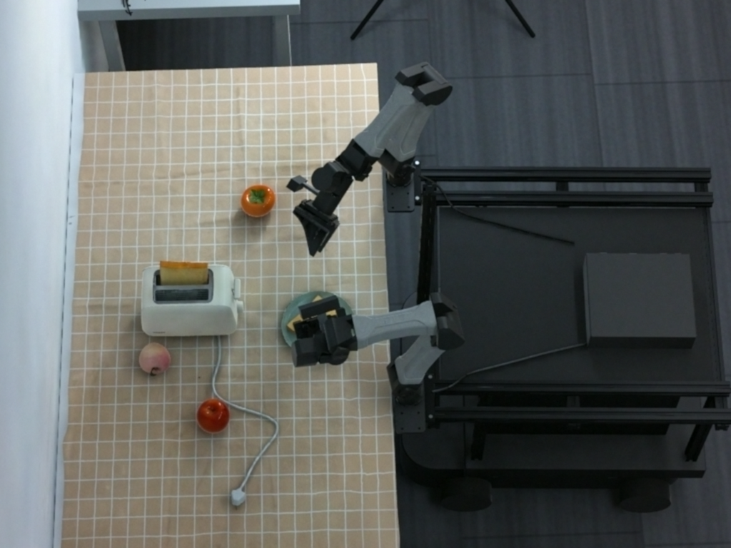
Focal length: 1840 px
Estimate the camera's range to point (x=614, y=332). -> Looks like 448 cm.
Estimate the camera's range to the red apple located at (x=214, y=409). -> Looks like 436 cm.
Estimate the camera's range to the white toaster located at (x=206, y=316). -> Looks like 440 cm.
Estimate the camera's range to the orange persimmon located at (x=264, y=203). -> Looks like 462 cm.
